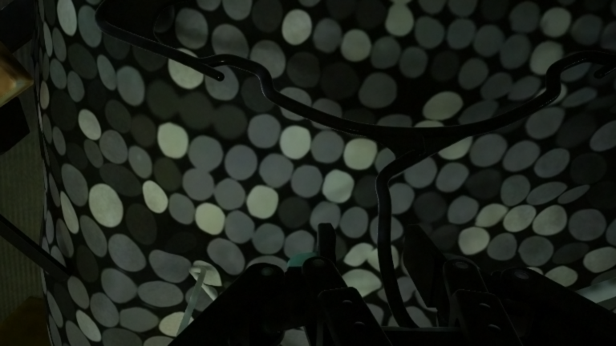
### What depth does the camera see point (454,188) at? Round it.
The camera is 30 cm from point (454,188).

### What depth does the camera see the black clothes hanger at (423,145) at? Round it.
The camera is 18 cm from the black clothes hanger at (423,145).

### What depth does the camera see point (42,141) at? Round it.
The camera is 40 cm from point (42,141).

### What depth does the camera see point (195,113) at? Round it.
The camera is 28 cm from point (195,113).

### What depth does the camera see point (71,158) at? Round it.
The camera is 32 cm from point (71,158).

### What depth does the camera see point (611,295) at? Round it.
The camera is 14 cm from point (611,295).

